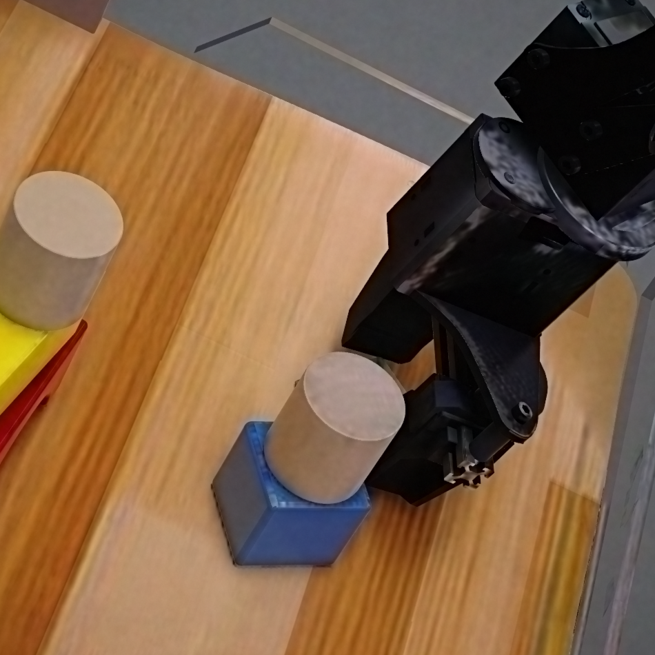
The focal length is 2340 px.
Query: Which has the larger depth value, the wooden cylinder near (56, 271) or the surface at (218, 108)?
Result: The surface at (218, 108) lies farther out.
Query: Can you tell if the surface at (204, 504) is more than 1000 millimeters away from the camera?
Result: No.
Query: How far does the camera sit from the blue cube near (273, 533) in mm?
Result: The depth is 630 millimeters.
